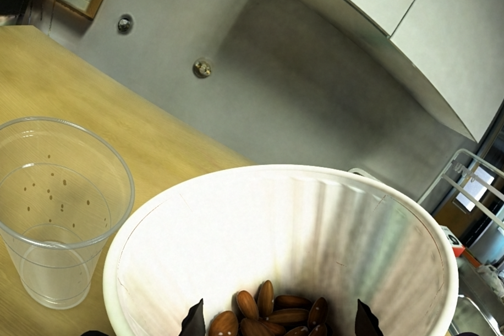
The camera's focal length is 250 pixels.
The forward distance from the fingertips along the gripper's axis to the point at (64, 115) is 159 millimetres.
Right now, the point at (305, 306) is 17 millimetres from the gripper tips.
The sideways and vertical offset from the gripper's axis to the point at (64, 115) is 332 millimetres left and 132 millimetres up.
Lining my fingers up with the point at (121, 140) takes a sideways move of 252 millimetres left.
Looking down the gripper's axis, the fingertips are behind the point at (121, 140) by 223 millimetres.
